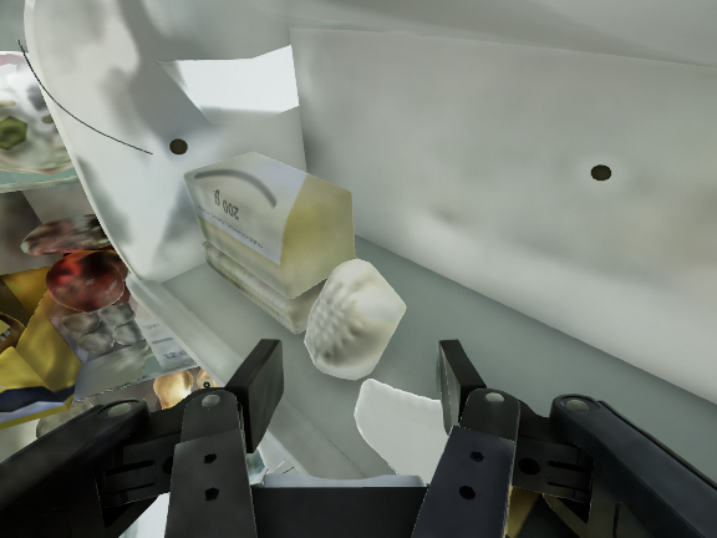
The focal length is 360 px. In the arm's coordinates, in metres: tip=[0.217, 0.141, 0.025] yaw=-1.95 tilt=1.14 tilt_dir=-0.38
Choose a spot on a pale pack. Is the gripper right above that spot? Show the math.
Pale pack: pixel (279, 238)
Going straight down, the gripper lands at: (362, 376)
Offset right in the image ≈ -0.034 m
Offset up in the image ≈ 0.031 m
Image right, in the arm's axes = (cos(yaw), sin(yaw)) = (cos(-1.95), sin(-1.95)) = (-0.370, -0.929)
Image up, in the arm's axes = (-sin(yaw), cos(yaw)) = (0.929, -0.370)
Move = offset right · image right + offset up · image up = -0.034 · (-0.370, -0.929) + 0.031 · (0.929, -0.370) = (0.041, 0.020) m
Target = tip + move = (0.217, 0.141) + (0.041, 0.020) = (0.258, 0.161) m
Distance to move = √(0.041² + 0.020²) = 0.046 m
Lined up (within 0.02 m)? 0.046 ≥ 0.02, so no
